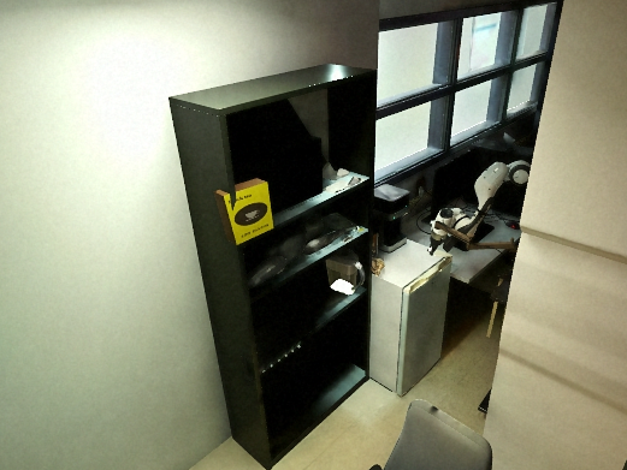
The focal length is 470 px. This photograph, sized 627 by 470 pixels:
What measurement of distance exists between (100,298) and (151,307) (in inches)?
9.41

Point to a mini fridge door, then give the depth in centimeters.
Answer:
[425, 310], 278.3 centimeters

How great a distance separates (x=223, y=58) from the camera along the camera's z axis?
1.91 m

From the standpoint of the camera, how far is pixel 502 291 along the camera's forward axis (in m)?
2.44

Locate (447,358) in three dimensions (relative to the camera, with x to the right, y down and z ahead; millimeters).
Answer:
(936, 868, 3242)

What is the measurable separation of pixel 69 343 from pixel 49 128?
832 millimetres

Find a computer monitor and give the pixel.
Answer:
(448,189)

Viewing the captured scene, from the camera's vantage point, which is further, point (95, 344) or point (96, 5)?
point (95, 344)

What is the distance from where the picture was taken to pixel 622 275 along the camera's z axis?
1.29 metres

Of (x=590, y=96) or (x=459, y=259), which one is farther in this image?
(x=459, y=259)

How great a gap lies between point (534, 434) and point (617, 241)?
0.90 meters

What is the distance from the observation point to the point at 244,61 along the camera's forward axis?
199.3 cm

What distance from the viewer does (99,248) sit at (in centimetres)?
179.8

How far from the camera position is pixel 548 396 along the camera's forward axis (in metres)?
1.65

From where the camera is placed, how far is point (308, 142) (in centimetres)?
208.3

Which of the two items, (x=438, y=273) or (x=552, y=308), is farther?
(x=438, y=273)

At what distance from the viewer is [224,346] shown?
232.6 centimetres

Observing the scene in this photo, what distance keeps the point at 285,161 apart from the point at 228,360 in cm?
105.5

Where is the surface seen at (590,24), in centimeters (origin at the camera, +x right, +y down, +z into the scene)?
(66.4, -50.5, 110.7)
